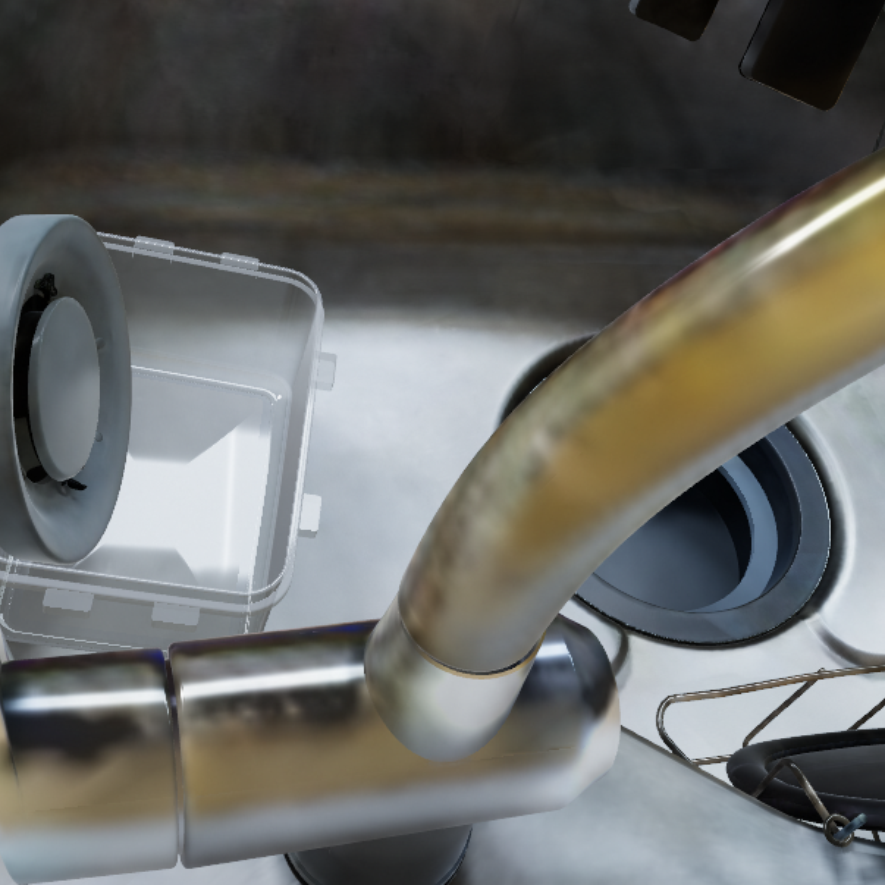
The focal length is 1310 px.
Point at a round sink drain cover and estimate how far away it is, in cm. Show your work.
Location: (50, 350)
Opposite edges: (45, 214), (45, 563)
Apparent size = 563 - 214 = 349 px
Actual size: about 13.5 cm
Distance = focal length * actual size / apparent size = 1310 * 13.5 / 349 = 50.7 cm
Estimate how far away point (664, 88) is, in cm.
73.3
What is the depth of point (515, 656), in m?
0.259
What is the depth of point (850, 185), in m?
0.206
